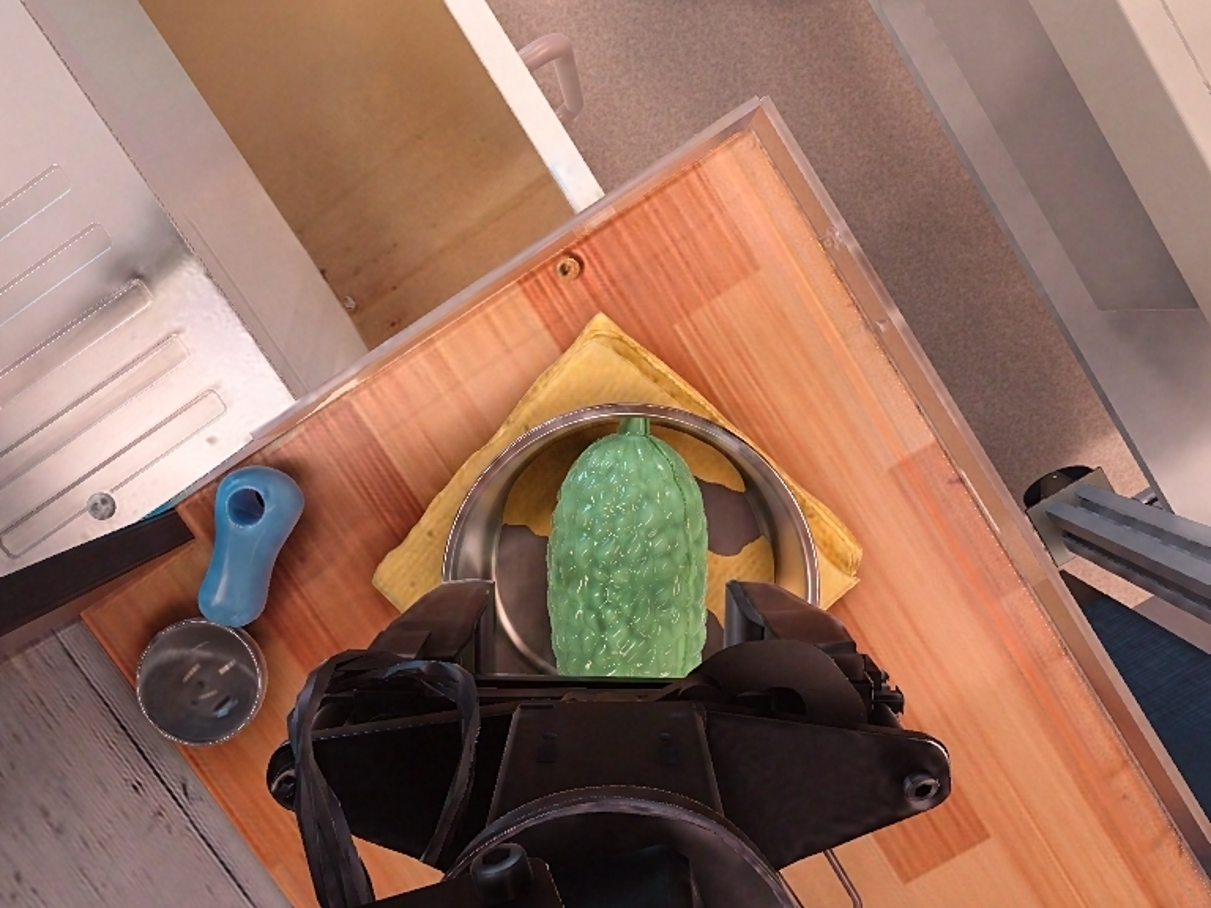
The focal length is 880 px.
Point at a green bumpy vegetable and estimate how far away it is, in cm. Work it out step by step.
Position in the image: (658, 530)
Endpoints: (547, 547), (707, 547)
Span in pixels = 707 - 547 = 160 px
Physical span ≈ 4.1 cm
Depth = focal length * physical span / span in pixels = 880 * 4.1 / 160 = 22.5 cm
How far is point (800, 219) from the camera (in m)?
0.24
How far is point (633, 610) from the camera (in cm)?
21.3
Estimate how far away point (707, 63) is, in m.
0.73
